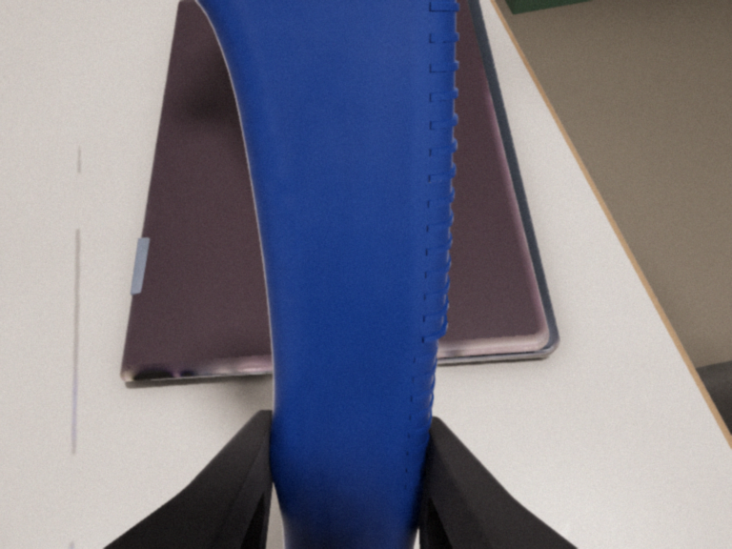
Measured from the camera, the closer of the spot at pixel (279, 297) and the spot at pixel (203, 391) is the spot at pixel (279, 297).
Seen from the camera, the spot at pixel (590, 266) lies at a depth of 0.36 m.
The distance from the camera to the spot at pixel (195, 381) is 0.34 m.
The spot at pixel (663, 177) has a depth from the camera of 1.35 m.
The spot at pixel (75, 196) lies at roughly 0.41 m from the camera.
The depth at the spot at pixel (684, 538) is 0.28 m.
The spot at pixel (75, 196) lies at a distance from the spot at pixel (203, 391) of about 0.18 m.
